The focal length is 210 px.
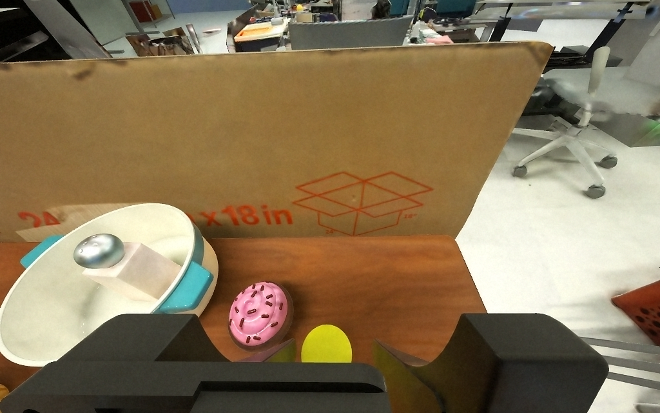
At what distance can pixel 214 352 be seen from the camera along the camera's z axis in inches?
2.14

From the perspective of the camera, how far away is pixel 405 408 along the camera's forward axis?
0.08 meters

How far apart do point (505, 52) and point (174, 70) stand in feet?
0.82

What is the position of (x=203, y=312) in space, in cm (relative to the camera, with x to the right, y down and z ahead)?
(-11.6, 9.7, 19.5)

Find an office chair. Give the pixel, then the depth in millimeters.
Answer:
(642, 93), 1045 millimeters

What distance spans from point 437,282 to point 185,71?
28.5cm

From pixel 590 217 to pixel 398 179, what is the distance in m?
1.62

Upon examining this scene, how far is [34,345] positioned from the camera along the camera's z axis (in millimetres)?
144

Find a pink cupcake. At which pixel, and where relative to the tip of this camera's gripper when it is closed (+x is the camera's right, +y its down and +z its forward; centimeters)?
(260, 310), offset (-5.2, -1.8, 0.9)

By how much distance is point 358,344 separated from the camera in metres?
0.17

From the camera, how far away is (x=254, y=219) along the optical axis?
0.876 ft

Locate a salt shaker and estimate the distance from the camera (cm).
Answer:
(136, 260), 16.9 cm

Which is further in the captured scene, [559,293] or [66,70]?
[559,293]

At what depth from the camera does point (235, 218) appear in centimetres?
26.6

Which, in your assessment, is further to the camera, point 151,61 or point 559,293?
point 559,293

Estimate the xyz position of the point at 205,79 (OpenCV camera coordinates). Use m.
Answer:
(-0.099, -0.101, 0.169)

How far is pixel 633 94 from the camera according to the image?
3.422ft

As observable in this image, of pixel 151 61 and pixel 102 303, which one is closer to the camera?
pixel 151 61

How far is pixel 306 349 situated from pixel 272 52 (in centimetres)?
20.4

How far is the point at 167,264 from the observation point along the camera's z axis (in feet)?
0.65
